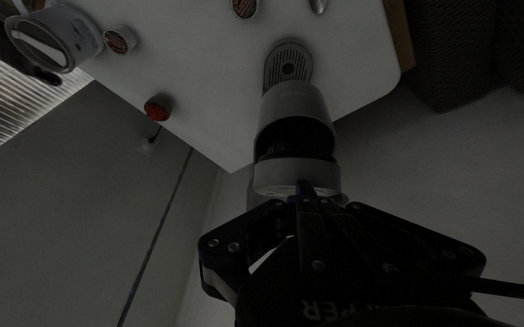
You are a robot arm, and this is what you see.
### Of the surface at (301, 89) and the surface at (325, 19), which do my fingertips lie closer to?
the surface at (301, 89)

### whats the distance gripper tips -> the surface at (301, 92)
0.133 m

